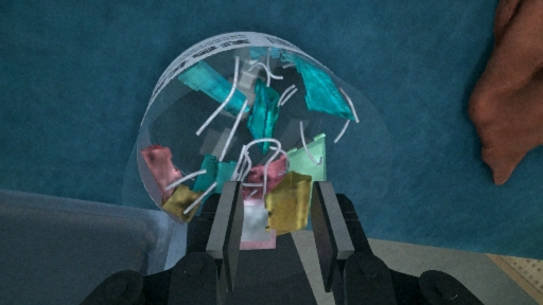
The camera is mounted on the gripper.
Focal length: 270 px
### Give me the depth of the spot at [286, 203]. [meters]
0.129 m.

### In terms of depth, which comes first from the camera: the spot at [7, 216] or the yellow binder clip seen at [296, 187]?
The yellow binder clip seen at [296, 187].

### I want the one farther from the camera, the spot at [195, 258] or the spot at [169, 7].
The spot at [169, 7].

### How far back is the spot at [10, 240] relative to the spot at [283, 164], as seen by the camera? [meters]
0.109 m.

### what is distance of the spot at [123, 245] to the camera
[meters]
0.317 m.

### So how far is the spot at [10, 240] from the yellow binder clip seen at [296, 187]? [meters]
0.326 m.

